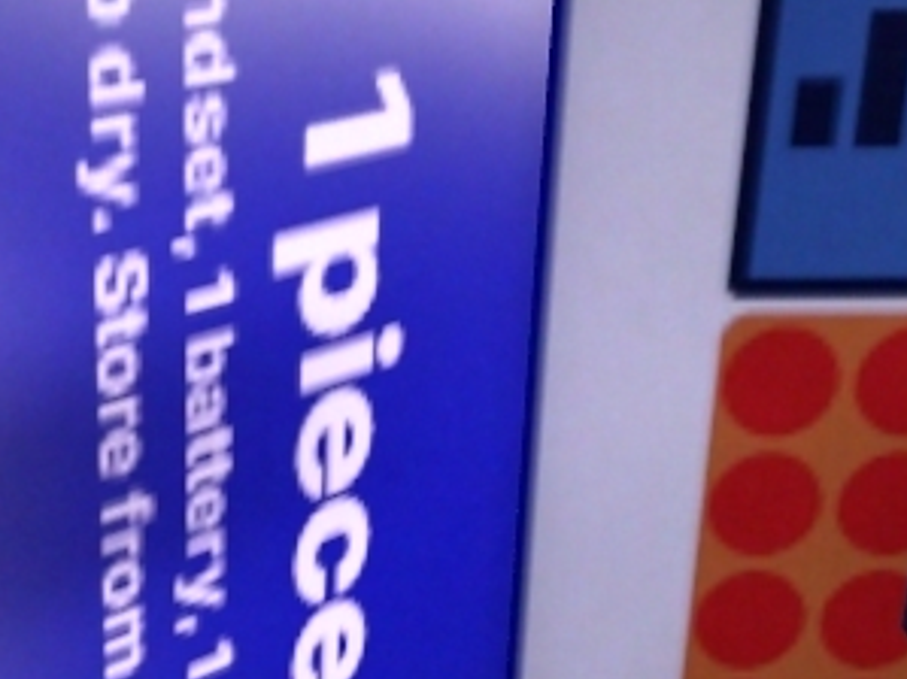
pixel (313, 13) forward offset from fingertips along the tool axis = 0.027 m.
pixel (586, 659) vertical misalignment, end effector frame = Down 0.032 m.
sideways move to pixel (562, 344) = Right 0.026 m.
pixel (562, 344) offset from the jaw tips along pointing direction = 0.044 m.
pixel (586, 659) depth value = 0.141 m.
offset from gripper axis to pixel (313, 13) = Right 0.007 m, up 0.018 m.
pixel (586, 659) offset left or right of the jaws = Right 0.030 m.
